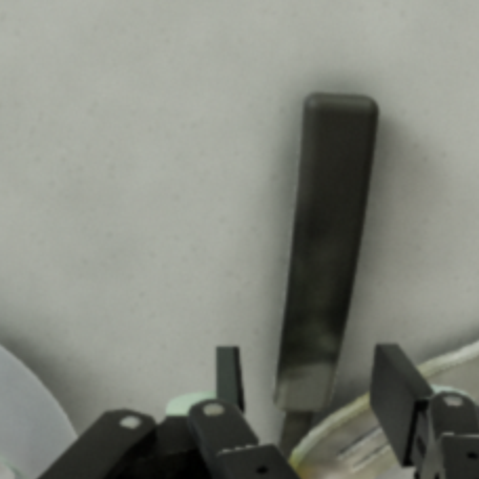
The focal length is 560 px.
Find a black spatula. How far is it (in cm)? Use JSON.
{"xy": [341, 188], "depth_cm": 16.6}
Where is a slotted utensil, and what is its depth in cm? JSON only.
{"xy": [463, 368], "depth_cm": 20.2}
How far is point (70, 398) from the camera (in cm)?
23.5
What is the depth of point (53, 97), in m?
0.172
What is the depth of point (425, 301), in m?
0.200
